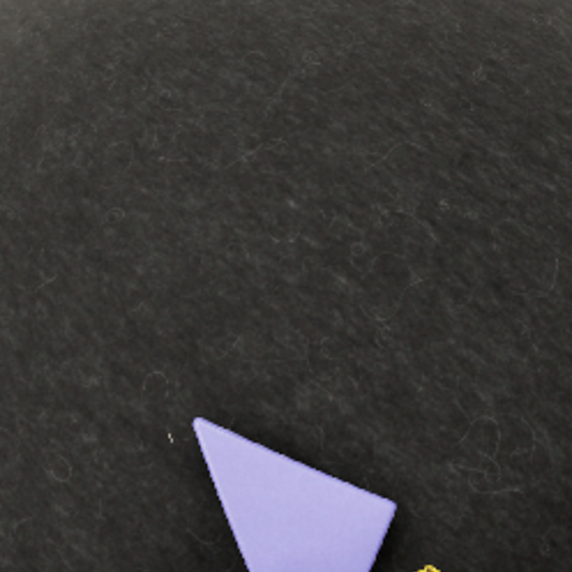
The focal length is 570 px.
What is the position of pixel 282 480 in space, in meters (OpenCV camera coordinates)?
(-0.001, 0.041, 0.115)

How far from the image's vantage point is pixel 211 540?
0.389 feet

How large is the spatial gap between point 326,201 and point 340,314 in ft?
0.101

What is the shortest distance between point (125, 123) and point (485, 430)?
12.8 cm

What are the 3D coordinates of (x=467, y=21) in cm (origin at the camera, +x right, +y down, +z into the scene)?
(5.9, -9.0, 17.0)

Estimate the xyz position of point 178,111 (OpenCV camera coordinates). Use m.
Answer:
(-0.032, -0.050, 0.157)

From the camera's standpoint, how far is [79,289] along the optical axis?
0.457 feet

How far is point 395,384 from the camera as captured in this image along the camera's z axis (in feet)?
0.426

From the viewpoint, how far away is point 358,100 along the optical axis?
0.517 feet

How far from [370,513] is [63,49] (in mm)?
166

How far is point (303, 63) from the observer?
0.163 meters

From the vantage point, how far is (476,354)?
0.432 feet

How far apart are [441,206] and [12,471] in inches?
5.10

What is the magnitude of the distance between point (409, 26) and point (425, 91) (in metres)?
0.028

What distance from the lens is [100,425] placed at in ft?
0.419

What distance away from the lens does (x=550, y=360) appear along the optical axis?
13.0 centimetres

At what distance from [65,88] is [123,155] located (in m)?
0.036

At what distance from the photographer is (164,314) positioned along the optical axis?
13.7 cm
